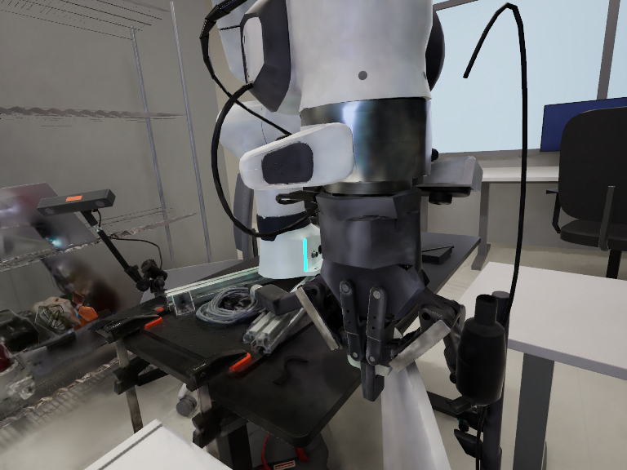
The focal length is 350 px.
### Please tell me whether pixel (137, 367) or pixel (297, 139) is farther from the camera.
pixel (137, 367)

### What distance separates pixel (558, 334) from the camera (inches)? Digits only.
27.6

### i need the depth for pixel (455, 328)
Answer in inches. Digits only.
15.6

